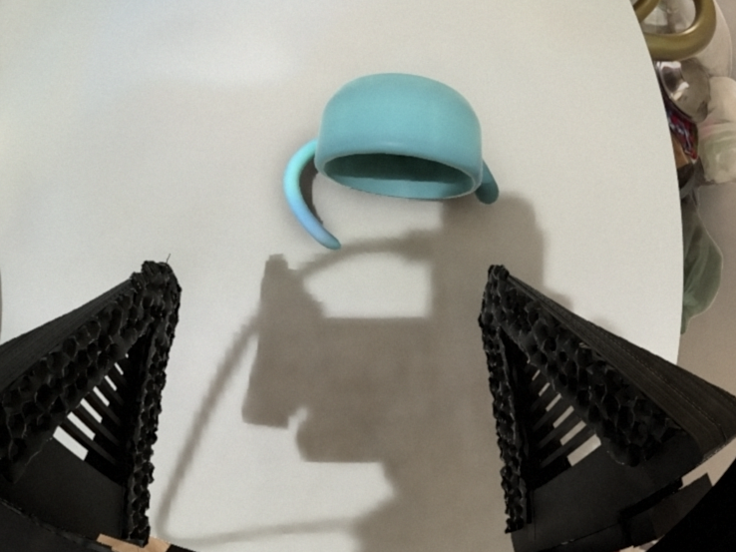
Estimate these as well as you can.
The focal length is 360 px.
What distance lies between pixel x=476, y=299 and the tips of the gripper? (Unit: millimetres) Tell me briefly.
89 mm.

